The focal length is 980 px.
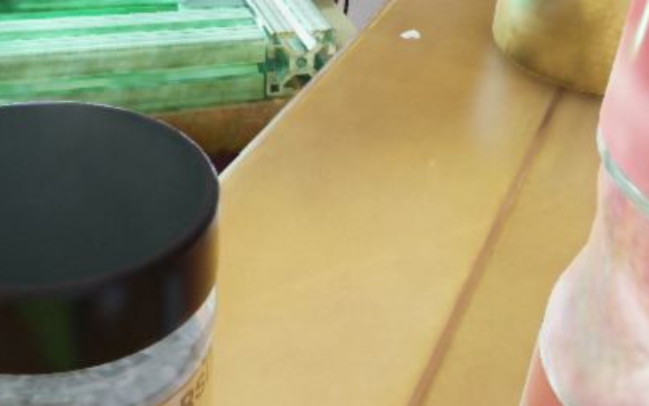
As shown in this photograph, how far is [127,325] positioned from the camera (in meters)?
0.123

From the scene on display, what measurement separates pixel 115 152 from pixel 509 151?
20.5 cm

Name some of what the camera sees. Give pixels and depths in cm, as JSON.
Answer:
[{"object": "red capped bottle", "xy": [648, 366], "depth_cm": 12.9}]

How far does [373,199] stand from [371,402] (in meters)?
0.083

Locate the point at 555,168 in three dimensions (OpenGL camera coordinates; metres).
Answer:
(0.076, 0.011, -0.317)

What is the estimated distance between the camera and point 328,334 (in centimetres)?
24.5

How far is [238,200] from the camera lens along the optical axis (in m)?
0.289

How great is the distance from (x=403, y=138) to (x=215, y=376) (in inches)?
4.87

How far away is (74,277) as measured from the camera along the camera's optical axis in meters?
0.118

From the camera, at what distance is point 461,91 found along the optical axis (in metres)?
0.355

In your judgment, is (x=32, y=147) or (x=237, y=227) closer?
(x=32, y=147)

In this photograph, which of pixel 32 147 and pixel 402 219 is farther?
pixel 402 219

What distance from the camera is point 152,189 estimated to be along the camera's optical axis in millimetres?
134

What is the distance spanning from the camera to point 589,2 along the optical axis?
1.120ft

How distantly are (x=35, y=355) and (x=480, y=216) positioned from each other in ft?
0.622

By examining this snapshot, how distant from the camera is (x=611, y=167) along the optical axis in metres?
0.125

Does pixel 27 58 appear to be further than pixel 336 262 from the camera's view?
Yes

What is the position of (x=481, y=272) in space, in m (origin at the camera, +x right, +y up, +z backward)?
(0.044, -0.019, -0.269)
